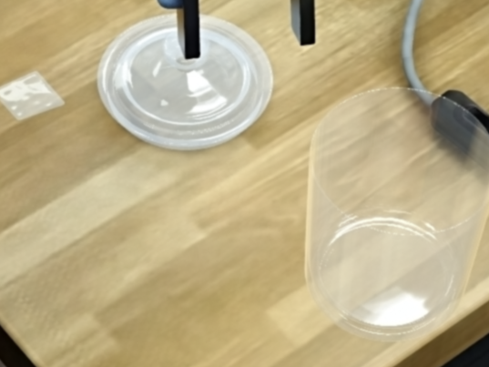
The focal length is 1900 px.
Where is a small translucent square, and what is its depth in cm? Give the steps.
Position in the image: (35, 100)
Endpoints: (5, 107), (50, 87)
Span in the image = sqrt((50 - 5)^2 + (107 - 87)^2) = 49 px
True span: about 2.7 cm
Depth = focal length * true span / span in the image = 1900 * 2.7 / 49 = 104.7 cm
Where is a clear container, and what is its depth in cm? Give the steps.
Position in the image: (384, 276)
Endpoints: (395, 341), (407, 88)
Span in the image = sqrt((407 - 395)^2 + (341 - 88)^2) = 253 px
True span: about 12.2 cm
Depth = focal length * true span / span in the image = 1900 * 12.2 / 253 = 91.6 cm
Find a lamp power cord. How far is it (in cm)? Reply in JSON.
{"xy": [412, 18], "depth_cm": 103.6}
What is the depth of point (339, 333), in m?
0.928
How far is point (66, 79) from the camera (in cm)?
102.1
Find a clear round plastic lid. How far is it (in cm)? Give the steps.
Position in the image: (137, 85)
Endpoints: (97, 81), (272, 81)
Span in the image = 272 - 97 = 175 px
True span: about 9.3 cm
Depth = focal length * true span / span in the image = 1900 * 9.3 / 175 = 101.0 cm
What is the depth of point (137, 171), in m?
0.984
